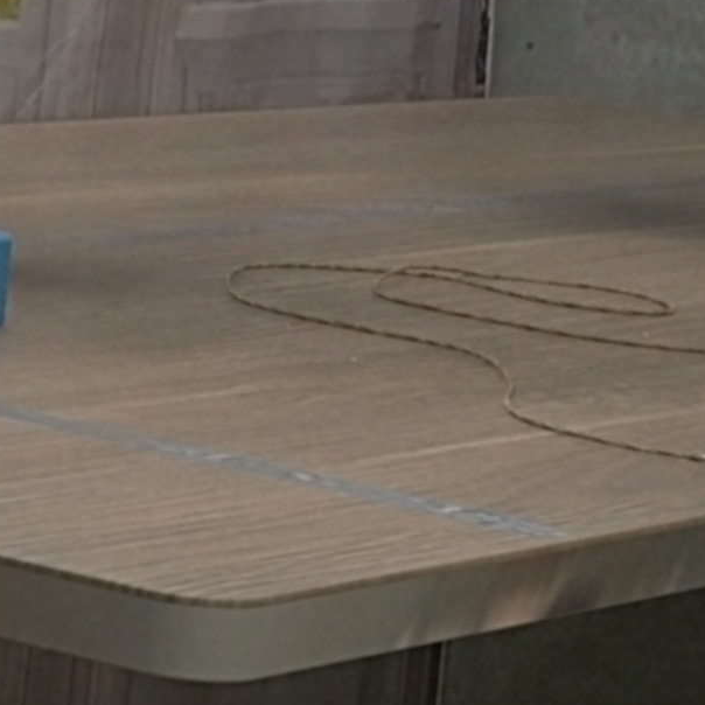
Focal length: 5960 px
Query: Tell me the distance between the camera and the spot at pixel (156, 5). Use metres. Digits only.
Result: 3.00
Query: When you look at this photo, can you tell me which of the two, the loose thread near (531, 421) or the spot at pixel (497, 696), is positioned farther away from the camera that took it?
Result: spot at pixel (497, 696)
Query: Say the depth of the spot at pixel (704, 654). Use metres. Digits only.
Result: 3.32
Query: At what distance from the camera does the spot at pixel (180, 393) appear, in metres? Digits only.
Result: 2.11
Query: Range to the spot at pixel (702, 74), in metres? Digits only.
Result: 3.29
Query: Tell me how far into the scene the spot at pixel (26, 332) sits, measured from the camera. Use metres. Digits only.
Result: 2.21
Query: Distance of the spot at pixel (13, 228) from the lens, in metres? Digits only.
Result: 2.50
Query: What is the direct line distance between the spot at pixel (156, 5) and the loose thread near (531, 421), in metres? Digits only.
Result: 0.91
